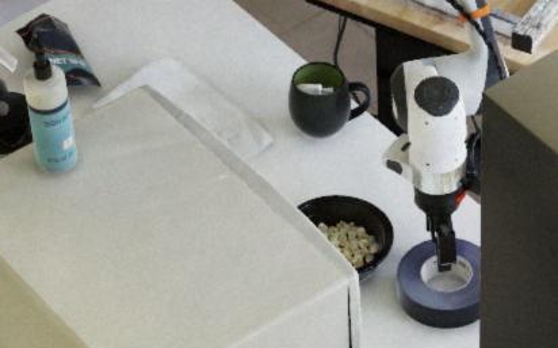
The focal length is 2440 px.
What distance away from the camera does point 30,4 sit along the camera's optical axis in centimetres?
524.6

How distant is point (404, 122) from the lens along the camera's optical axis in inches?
145.52

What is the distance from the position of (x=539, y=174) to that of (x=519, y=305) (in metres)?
0.191

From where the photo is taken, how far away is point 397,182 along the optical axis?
4030mm

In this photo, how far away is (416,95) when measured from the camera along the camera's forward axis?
3624mm

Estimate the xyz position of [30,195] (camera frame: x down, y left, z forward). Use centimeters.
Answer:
(3.2, 36.8, 361.1)

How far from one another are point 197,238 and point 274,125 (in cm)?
64.6

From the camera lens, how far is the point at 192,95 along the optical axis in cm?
419.7

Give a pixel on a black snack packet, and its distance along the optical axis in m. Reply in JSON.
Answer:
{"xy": [48, 29], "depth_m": 4.249}

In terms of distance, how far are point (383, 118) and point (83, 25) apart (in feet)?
1.885

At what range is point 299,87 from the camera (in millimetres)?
4051

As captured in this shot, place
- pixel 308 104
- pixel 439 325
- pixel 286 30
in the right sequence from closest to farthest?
pixel 439 325, pixel 308 104, pixel 286 30

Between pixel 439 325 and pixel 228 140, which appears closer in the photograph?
pixel 439 325

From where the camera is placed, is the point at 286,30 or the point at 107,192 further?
the point at 286,30

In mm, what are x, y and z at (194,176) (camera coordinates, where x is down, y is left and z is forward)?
(4, 126, 3620)

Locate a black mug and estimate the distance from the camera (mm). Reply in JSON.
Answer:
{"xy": [317, 123], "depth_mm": 4054}

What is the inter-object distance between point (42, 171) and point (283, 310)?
1.533 feet

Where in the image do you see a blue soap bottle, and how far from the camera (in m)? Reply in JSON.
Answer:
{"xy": [53, 100], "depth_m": 3.536}

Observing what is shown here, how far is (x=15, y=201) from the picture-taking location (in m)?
3.605

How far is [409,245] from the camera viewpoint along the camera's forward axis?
392.6cm
